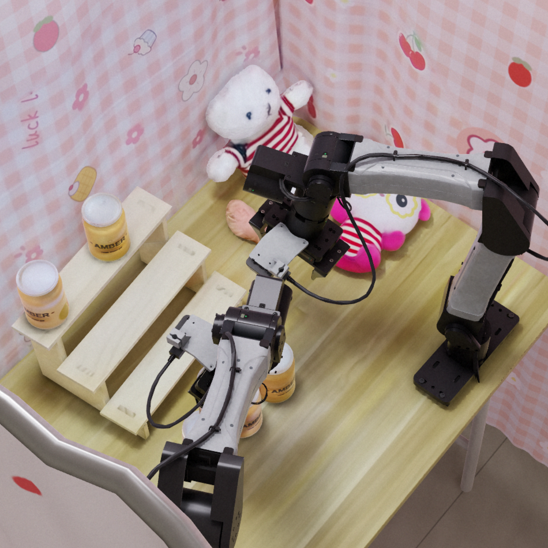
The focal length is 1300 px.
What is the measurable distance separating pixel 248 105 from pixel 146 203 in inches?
9.72

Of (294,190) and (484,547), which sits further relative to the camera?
(484,547)

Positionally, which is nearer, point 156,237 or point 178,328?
point 178,328

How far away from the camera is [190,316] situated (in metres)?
1.78

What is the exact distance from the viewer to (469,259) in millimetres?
1813

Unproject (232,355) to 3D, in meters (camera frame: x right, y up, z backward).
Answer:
(-0.049, -0.097, -1.547)

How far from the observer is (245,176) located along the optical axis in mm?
2210

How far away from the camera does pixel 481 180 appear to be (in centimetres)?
165.2

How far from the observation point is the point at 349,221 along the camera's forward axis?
2130mm

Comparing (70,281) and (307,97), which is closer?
(70,281)

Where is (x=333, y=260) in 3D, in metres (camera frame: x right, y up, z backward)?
(0.085, 0.020, -1.868)

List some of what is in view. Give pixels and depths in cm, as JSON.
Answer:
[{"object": "orange jar", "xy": [39, 300], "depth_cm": 183.4}, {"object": "wooden tiered shelf", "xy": [110, 343], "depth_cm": 195.4}]

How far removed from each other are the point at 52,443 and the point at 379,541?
2055 mm

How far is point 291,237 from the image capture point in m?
1.84

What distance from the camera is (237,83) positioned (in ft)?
7.00

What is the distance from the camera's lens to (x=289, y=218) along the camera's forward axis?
72.11 inches

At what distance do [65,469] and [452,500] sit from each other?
2112 millimetres

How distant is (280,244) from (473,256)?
27.0 cm
